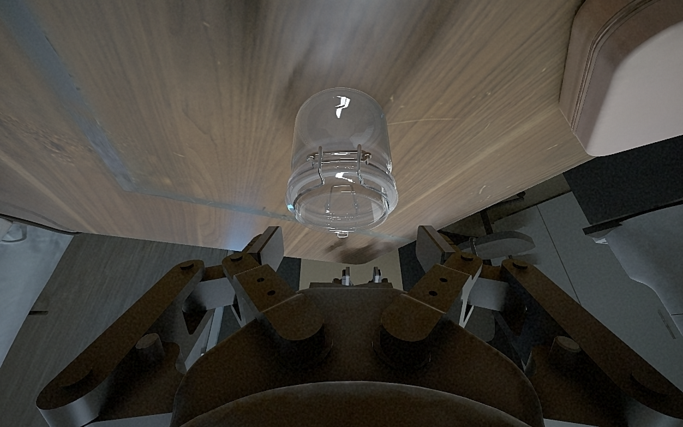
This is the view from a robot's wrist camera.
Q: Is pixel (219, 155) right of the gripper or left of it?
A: left
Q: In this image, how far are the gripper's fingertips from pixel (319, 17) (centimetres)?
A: 13.1 cm
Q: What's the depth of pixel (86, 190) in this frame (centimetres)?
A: 29.6 cm
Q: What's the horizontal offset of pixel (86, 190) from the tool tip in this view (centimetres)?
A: 33.5 cm left
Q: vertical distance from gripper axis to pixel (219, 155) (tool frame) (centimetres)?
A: 4.2 cm up
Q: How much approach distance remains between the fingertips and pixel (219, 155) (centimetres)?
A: 10.3 cm
